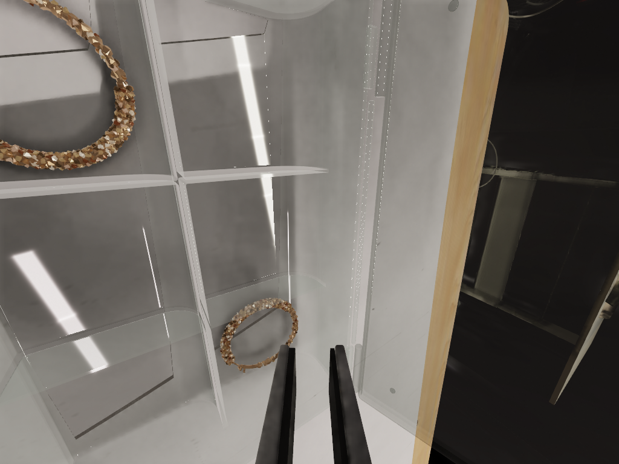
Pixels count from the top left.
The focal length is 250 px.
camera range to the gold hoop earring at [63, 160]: 3 inches.
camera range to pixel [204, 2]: 3 inches.
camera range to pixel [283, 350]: 4 inches.
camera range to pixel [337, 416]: 3 inches.
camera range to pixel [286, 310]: 6 inches.
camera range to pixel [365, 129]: 6 inches.
